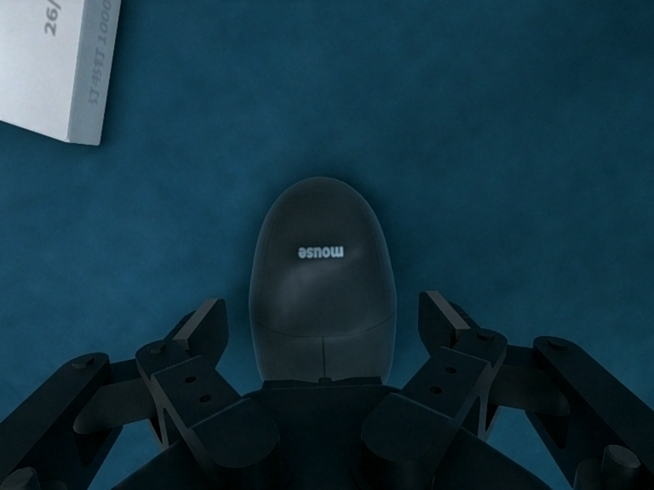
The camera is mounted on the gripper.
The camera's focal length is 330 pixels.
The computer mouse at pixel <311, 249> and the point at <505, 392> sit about 7.8 centimeters from each other.
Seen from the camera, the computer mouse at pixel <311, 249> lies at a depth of 12.8 centimeters.
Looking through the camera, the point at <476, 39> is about 14.2 centimeters away.
